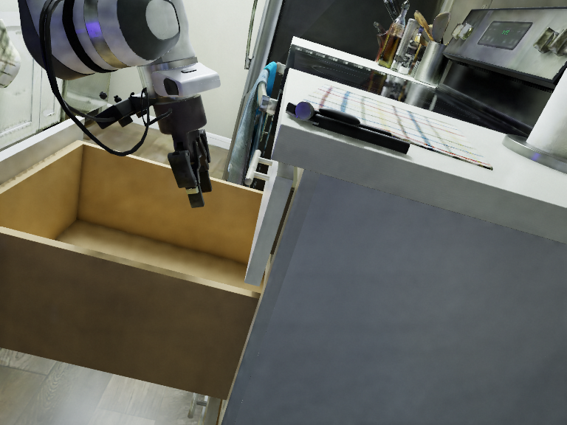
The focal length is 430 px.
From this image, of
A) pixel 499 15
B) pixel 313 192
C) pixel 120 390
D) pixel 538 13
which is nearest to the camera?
pixel 313 192

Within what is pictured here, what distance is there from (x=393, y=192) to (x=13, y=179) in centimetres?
60.0

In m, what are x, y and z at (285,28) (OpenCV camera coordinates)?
(0.009, -0.901, 2.109)

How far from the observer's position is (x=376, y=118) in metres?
0.603

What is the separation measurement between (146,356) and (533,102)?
0.988m

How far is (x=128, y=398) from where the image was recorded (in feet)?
3.754

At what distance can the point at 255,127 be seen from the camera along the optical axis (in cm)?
138.0

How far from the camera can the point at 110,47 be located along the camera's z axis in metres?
0.510

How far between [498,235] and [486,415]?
0.974ft

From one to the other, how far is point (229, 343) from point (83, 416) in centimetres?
67.8

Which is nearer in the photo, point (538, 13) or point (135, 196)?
point (135, 196)

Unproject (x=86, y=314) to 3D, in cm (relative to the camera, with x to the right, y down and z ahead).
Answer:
(-28.2, 14.7, 61.9)

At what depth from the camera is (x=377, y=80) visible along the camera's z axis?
1.231 meters

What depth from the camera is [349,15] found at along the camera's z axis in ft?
6.813

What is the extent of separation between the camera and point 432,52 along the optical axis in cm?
162.7

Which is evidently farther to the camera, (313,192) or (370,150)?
(313,192)

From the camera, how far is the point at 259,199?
0.933 m
